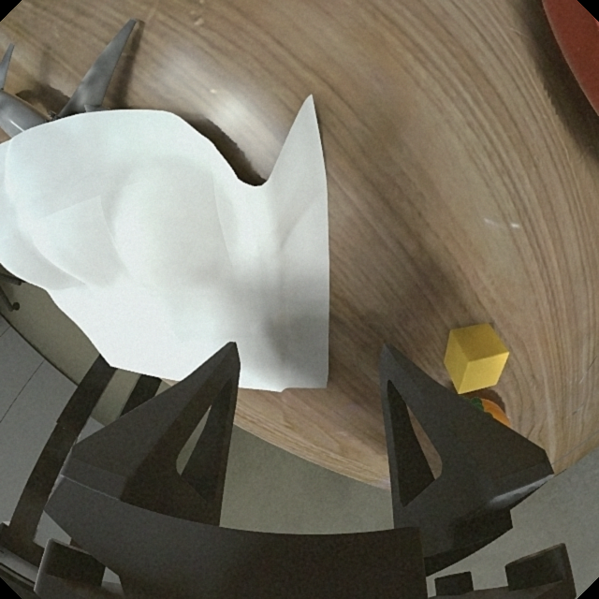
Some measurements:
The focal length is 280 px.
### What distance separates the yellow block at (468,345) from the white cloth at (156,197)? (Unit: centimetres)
About 15.5 cm

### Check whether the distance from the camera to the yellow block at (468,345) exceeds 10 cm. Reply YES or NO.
YES

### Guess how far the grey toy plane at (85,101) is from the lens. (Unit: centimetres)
About 6.7 cm

